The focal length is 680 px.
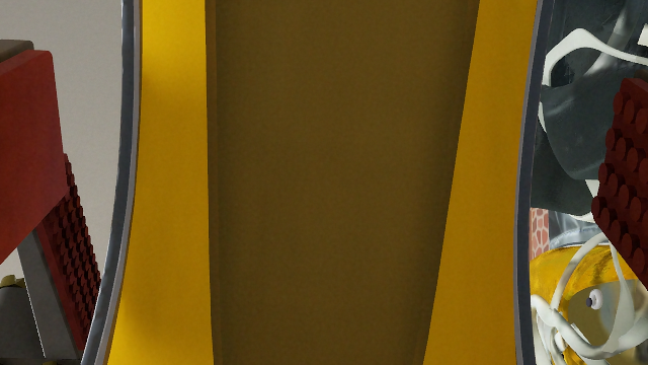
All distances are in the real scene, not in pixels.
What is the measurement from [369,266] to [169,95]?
1.36 inches

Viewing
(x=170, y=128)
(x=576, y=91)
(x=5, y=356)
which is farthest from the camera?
(x=576, y=91)

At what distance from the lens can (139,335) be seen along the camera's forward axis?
68 mm

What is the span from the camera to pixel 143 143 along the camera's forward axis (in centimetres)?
7.5

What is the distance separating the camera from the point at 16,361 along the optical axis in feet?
0.628

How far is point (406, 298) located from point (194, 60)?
1.61 inches

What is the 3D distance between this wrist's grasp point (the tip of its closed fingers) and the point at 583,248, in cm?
26.9

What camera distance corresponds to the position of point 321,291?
3.47 inches

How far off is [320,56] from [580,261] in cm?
28.4

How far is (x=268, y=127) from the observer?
91 millimetres

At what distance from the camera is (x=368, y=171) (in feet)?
0.296

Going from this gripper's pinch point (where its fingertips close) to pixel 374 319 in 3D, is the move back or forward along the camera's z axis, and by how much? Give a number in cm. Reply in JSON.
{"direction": "back", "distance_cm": 1.8}

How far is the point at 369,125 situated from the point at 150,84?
0.030 meters

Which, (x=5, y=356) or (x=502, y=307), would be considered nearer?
(x=502, y=307)

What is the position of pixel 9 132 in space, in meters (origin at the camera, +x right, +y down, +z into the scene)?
(-0.038, -0.006, 0.082)

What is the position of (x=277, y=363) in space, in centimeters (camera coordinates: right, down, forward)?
(-0.6, 2.3, 8.7)

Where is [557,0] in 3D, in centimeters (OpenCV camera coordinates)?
(10.6, -8.2, 31.0)

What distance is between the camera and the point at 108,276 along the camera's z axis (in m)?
0.089

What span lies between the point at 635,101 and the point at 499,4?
0.028 meters

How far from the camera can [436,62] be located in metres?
0.092

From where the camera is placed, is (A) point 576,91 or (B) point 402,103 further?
(A) point 576,91

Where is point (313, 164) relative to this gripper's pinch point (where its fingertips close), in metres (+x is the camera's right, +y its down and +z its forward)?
(-0.002, 0.008, -0.016)

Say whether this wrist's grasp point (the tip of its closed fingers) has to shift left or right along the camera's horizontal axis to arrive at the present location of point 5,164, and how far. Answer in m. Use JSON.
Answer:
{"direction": "left", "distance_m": 0.039}

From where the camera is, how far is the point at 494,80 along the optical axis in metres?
0.071

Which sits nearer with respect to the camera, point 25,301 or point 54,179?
point 54,179

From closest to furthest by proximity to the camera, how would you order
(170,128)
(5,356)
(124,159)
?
(170,128) < (124,159) < (5,356)
